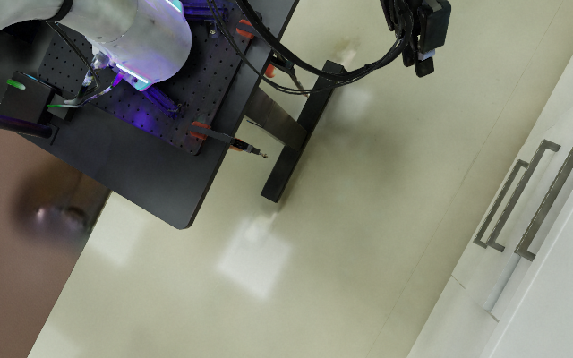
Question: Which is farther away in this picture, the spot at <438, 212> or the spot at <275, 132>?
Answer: The spot at <438, 212>.

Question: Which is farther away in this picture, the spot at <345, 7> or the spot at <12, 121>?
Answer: The spot at <345, 7>.

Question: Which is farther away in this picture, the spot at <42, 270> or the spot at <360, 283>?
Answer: The spot at <42, 270>.

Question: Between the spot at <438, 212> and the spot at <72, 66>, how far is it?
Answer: 1.15 metres.

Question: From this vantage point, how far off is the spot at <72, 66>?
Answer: 0.87 metres.

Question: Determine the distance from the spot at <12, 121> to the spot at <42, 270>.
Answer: 1.24 metres.

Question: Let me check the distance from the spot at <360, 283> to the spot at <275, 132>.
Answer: 0.62 metres.

